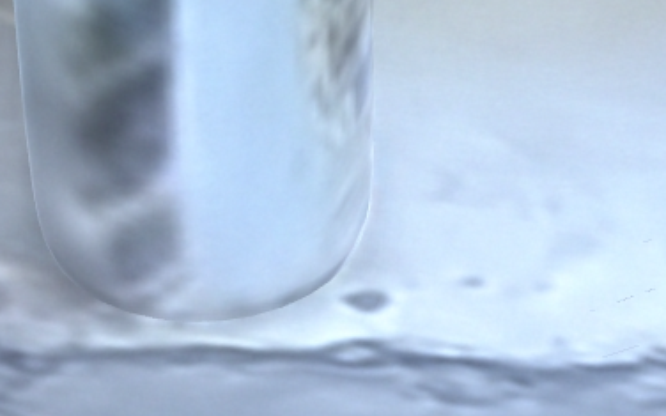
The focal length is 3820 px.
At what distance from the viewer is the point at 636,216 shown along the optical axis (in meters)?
0.949

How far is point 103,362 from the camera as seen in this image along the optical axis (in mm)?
897

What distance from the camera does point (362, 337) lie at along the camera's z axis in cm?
90.6

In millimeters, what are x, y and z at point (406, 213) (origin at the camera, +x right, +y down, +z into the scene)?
(18, 1, 949)

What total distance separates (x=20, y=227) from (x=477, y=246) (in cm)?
11.3

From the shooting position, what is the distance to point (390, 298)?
920 millimetres

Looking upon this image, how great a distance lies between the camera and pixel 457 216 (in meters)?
0.948

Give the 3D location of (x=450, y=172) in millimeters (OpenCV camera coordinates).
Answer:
(30, -9, 964)

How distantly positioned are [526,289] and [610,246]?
2.8 cm

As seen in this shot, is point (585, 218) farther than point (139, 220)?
Yes

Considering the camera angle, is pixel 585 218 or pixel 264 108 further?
pixel 585 218

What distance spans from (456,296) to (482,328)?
0.015m

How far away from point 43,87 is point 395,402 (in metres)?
0.110

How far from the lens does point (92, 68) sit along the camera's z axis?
2.850 feet

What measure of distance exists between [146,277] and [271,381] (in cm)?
4.0

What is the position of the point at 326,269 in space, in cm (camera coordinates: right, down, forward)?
(-0.1, 1.5, 91.6)

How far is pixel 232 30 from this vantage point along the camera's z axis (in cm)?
85.7

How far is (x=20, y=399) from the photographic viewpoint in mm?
885

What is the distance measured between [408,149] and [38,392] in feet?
0.442

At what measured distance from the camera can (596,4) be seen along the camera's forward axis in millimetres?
1031
